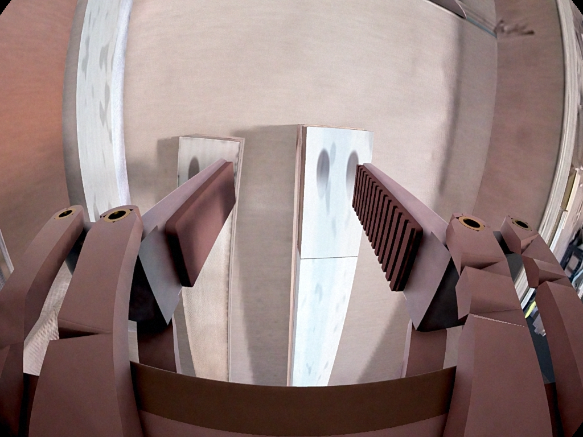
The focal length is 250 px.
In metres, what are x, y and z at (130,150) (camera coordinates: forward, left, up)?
(0.183, 0.147, 0.062)

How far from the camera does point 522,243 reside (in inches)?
1.31

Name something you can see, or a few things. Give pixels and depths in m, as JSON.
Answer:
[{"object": "pale blue wooden strip", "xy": [313, 305], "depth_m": 0.189}]

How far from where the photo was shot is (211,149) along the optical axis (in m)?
0.155

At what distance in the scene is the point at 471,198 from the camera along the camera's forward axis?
0.780 feet

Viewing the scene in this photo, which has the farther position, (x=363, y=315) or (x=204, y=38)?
(x=363, y=315)

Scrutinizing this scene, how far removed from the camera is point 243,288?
25.0 centimetres

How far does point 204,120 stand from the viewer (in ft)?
0.601

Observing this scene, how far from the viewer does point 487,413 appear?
0.010 meters

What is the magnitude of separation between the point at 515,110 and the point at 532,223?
0.398 ft

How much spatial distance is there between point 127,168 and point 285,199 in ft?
0.501

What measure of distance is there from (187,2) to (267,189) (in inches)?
7.42

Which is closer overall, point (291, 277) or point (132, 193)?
point (132, 193)

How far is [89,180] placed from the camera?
0.168 m

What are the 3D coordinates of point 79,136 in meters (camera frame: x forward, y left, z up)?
(0.151, 0.188, 0.073)

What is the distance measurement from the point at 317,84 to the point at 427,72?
0.368 ft

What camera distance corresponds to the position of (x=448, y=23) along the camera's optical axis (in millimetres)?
157

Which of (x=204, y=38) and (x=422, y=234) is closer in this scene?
(x=422, y=234)
